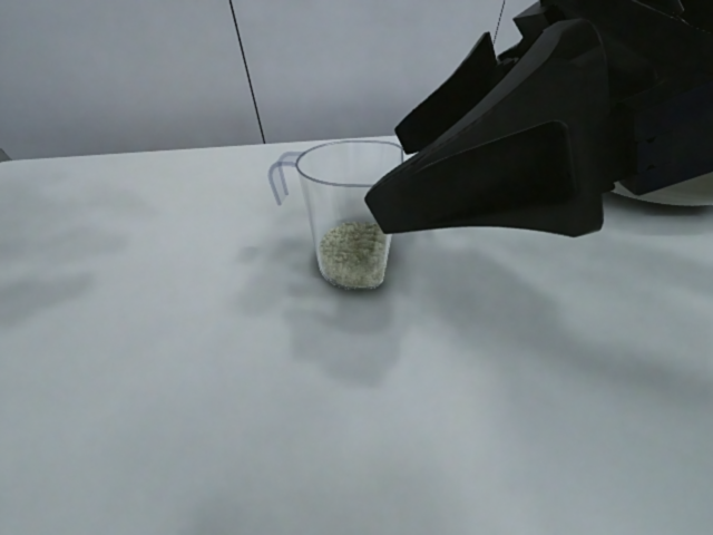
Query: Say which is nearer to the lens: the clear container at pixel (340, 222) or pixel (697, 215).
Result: Between pixel (697, 215) and the clear container at pixel (340, 222), the nearer to the camera turns out to be the clear container at pixel (340, 222).
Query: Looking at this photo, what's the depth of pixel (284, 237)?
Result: The distance between the camera and pixel (284, 237) comes out to 22.5 cm.
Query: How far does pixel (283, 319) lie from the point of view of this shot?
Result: Seen from the camera, pixel (283, 319) lies at a depth of 16.0 cm.
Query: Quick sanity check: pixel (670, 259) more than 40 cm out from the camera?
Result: Nope
